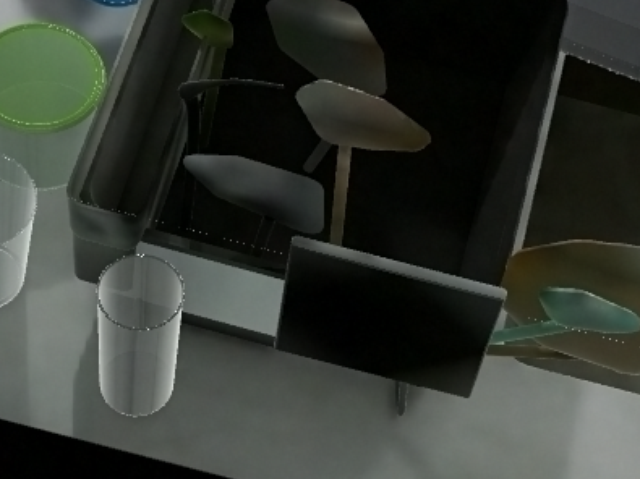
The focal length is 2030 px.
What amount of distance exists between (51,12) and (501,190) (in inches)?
14.99

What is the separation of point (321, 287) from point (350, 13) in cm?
23.2

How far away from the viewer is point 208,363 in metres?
1.373

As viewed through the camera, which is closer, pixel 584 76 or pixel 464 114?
pixel 464 114

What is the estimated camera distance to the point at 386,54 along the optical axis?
1.479 metres

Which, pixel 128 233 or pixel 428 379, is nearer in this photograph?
pixel 428 379

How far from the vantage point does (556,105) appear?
1818mm

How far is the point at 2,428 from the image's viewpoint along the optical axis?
4.420ft

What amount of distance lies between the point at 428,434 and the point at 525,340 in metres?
0.351

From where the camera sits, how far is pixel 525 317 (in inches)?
50.36

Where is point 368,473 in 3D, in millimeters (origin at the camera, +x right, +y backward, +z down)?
(32, -1343, 154)

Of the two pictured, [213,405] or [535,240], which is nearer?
[213,405]

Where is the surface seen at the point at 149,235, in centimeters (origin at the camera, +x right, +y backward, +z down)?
(-10.5, -126.2, -0.3)

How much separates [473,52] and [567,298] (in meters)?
0.337

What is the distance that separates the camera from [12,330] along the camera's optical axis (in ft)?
4.499

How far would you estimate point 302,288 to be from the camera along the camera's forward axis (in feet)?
3.604

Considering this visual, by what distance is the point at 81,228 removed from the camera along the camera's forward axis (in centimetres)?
125.3
